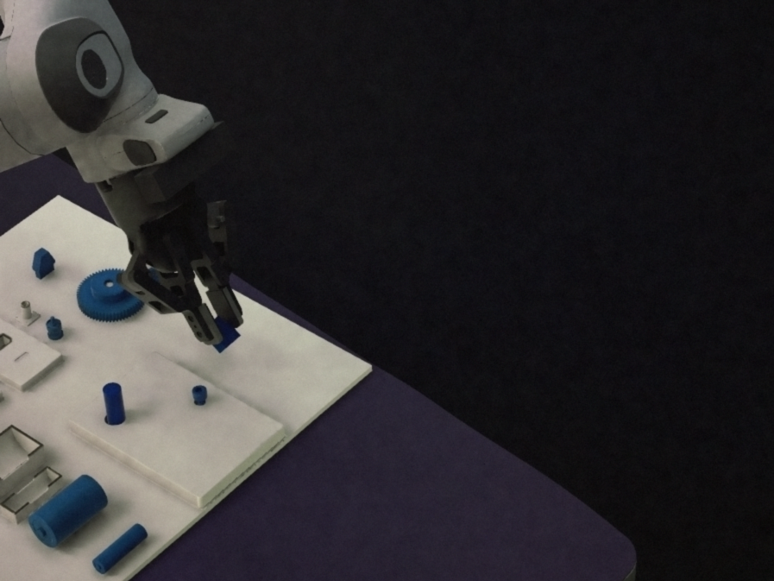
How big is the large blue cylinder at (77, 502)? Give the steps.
Physical span ~ 6.5 cm
Opposite edges: (36, 536), (100, 485)
Apparent span = sqrt((100 - 36)**2 + (536 - 485)**2) = 82 px
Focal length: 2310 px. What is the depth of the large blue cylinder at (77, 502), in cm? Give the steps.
Depth = focal length * physical span / apparent span = 2310 * 6.5 / 82 = 183.1 cm
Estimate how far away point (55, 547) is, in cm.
186.6
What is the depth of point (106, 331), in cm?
205.4
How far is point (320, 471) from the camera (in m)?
1.934
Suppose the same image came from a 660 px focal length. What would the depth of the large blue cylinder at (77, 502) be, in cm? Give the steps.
Depth = focal length * physical span / apparent span = 660 * 6.5 / 82 = 52.3 cm
